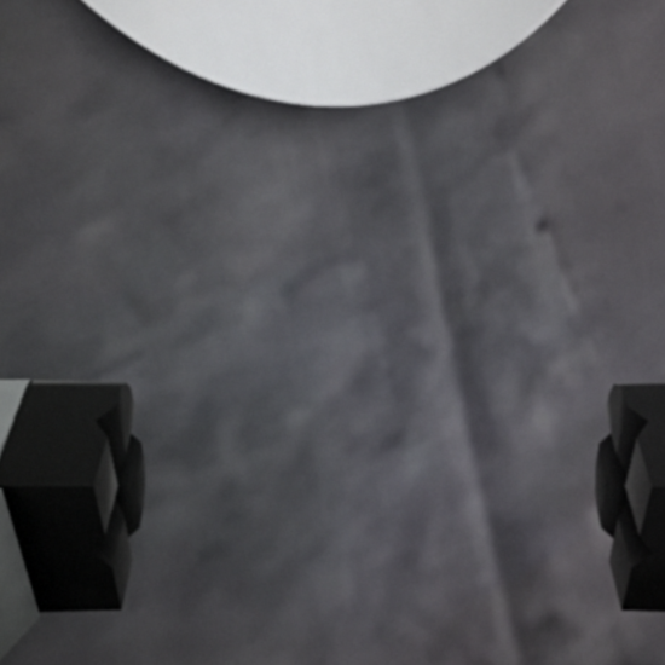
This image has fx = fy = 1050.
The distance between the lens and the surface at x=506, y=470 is 273 mm.
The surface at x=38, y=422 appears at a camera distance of 101 mm.
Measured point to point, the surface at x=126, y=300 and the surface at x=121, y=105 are 52 mm apart.
